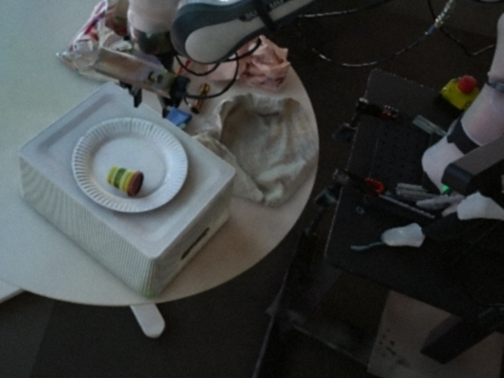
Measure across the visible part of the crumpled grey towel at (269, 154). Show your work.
True size ≈ 27.6 cm
Opposite edges: (229, 96), (295, 192)
Apparent size = √((295 − 229)² + (192 − 96)²) = 116 px
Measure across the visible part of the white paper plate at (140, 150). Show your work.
True size ≈ 22.2 cm
Opposite edges: (71, 164), (186, 164)
Apparent size = 186 − 71 = 115 px
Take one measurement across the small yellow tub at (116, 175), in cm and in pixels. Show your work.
True size ≈ 6.8 cm
Opposite edges: (109, 171), (141, 187)
Apparent size = √((141 − 109)² + (187 − 171)²) = 36 px
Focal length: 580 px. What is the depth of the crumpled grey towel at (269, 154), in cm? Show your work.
Distance from the camera = focal length × true size / apparent size = 580 × 27.6 / 116 = 138.0 cm
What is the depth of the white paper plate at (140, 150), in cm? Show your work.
Distance from the camera = focal length × true size / apparent size = 580 × 22.2 / 115 = 112.0 cm
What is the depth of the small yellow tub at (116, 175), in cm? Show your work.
Distance from the camera = focal length × true size / apparent size = 580 × 6.8 / 36 = 109.6 cm
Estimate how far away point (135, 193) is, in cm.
110.4
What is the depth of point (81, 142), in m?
1.140
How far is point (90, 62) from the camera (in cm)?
144.2
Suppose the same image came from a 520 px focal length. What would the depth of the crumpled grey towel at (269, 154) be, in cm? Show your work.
Distance from the camera = focal length × true size / apparent size = 520 × 27.6 / 116 = 123.7 cm
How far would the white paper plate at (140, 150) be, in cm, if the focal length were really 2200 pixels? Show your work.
Distance from the camera = focal length × true size / apparent size = 2200 × 22.2 / 115 = 424.7 cm
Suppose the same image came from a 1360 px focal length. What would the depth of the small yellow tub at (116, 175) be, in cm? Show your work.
Distance from the camera = focal length × true size / apparent size = 1360 × 6.8 / 36 = 256.9 cm
